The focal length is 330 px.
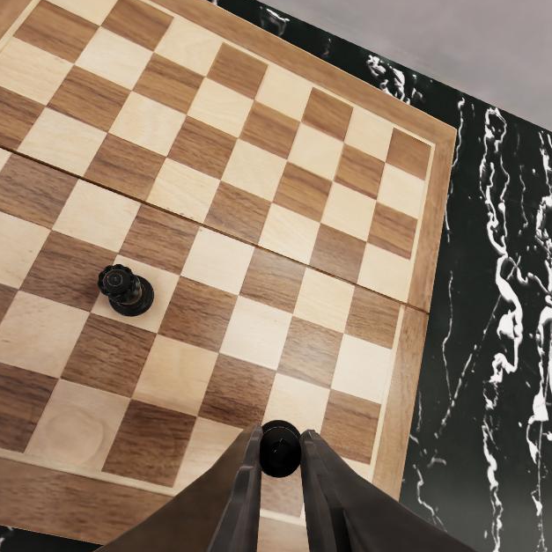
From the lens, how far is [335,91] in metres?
0.21

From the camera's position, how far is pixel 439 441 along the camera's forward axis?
20.6cm

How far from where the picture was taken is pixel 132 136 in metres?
0.17

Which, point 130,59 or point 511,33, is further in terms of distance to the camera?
point 511,33

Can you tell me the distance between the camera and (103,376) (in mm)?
143

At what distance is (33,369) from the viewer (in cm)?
13.7

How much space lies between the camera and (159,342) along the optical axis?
0.15 meters

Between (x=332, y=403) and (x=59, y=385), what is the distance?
125 millimetres

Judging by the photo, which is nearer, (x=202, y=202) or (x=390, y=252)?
(x=202, y=202)

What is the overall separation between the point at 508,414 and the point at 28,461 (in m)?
0.28

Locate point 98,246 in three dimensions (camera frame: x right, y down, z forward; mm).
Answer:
(-83, -14, 153)

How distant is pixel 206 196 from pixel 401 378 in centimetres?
14.5

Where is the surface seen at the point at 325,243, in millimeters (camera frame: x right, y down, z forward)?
(28, -19, 186)

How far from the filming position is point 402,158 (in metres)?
0.22

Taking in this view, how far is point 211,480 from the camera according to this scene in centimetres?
6.6

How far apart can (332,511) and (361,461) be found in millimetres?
126

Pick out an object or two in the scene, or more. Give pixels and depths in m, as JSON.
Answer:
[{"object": "black chessman", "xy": [128, 286], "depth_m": 0.119}]

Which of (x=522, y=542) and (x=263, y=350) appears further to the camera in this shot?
(x=522, y=542)
